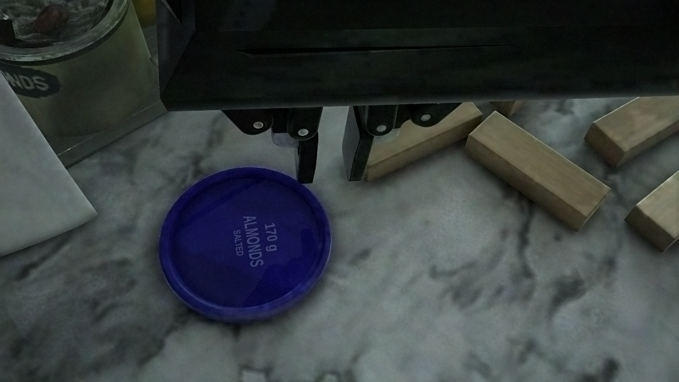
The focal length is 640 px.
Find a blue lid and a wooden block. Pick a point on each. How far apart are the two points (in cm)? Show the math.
Blue lid: at (257, 222), depth ≈ 33.4 cm
Wooden block: at (552, 186), depth ≈ 33.6 cm
Gap across the image ≈ 15.5 cm
Depth gap = 33.6 − 33.4 = 0.2 cm
Total distance = √(gap across the image² + depth gap²) = √(15.5² + 0.2²) = 15.5 cm
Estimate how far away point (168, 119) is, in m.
0.38
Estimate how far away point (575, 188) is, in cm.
33.6
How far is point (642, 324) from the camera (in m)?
0.31
